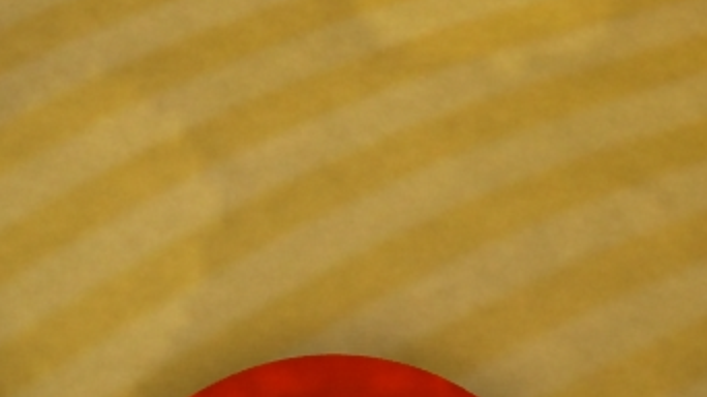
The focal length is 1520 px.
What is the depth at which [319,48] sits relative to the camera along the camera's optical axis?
5.05 inches

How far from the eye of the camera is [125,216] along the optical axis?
0.12 meters

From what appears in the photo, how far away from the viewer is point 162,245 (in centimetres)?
11.7

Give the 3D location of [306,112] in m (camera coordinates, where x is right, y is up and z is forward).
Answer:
(-0.004, 0.007, 0.124)

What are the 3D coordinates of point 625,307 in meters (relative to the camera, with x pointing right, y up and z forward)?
(0.020, -0.008, 0.113)

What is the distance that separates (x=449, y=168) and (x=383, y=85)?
0.033 ft

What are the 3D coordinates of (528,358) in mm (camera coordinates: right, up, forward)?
(13, -12, 111)

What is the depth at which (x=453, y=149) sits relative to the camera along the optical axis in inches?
4.79

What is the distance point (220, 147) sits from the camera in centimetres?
12.2

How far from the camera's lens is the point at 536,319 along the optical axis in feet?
0.37

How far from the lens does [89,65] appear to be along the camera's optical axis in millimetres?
126

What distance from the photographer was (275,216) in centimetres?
11.8

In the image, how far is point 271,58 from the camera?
0.418 feet
